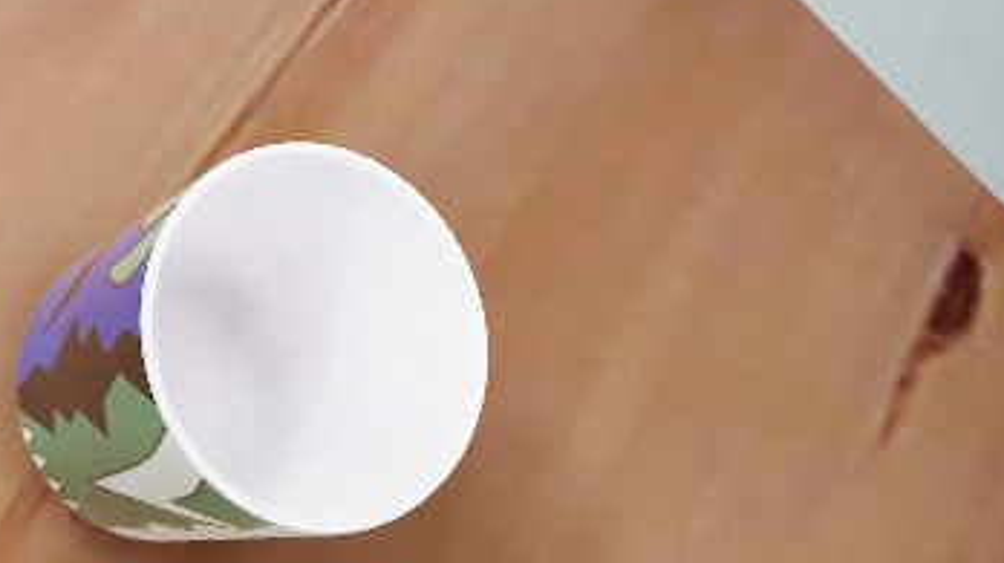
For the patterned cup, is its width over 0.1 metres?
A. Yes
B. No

B

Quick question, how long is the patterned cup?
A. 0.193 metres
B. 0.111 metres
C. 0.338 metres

B

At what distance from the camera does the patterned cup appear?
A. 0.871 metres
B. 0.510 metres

B

